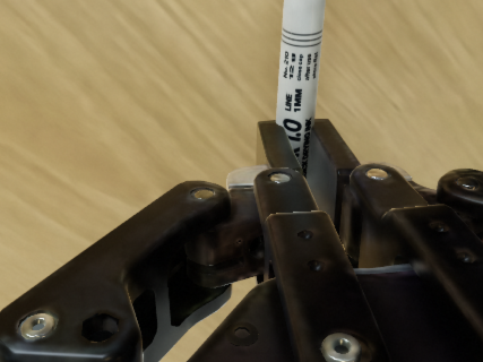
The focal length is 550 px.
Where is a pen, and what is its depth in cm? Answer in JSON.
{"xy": [300, 20], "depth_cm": 14.4}
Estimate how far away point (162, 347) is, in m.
0.112
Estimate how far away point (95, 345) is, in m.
0.081
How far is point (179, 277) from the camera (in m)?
0.131
